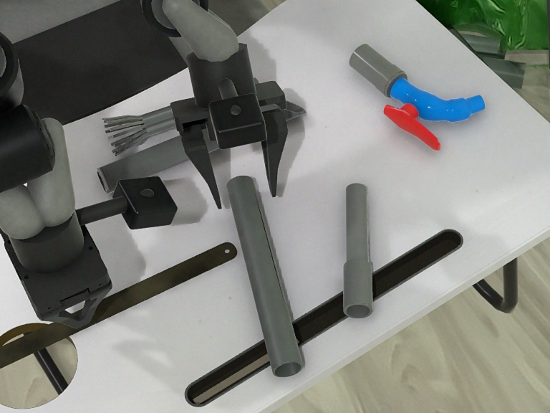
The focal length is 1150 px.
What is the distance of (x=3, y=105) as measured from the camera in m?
0.871

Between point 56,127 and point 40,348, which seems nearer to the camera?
point 56,127

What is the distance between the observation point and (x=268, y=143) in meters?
1.044

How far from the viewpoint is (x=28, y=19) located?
1391 millimetres

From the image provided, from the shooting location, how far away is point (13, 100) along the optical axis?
0.879 meters

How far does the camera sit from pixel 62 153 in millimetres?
899

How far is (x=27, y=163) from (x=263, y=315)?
0.880 feet

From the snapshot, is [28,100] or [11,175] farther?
[28,100]

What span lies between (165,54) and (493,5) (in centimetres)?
45.4

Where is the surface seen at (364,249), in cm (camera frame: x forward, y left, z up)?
(106.5, -8.3, -4.0)

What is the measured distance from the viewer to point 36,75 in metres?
1.326

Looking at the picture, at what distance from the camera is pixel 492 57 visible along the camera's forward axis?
1.552m

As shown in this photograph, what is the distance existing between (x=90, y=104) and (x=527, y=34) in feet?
1.944

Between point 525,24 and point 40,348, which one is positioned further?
point 525,24

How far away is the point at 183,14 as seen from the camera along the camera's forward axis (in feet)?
3.231

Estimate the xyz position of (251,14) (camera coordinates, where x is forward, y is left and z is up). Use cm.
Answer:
(137.5, 2.9, 23.0)

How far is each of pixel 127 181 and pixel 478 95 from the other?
0.396m
